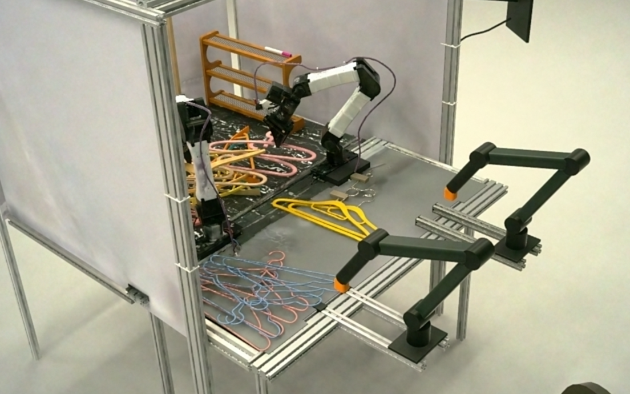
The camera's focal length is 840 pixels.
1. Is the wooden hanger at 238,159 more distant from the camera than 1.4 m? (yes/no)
yes
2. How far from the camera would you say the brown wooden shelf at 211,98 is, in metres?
3.61
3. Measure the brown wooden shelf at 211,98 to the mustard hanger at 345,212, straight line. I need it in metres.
1.03
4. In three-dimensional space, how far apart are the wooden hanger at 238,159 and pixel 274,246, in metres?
0.40
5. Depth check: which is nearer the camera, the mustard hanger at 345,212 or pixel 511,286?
mustard hanger at 345,212
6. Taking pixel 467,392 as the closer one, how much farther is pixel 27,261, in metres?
0.80
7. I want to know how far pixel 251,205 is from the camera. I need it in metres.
2.96
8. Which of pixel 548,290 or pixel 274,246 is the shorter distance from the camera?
pixel 274,246
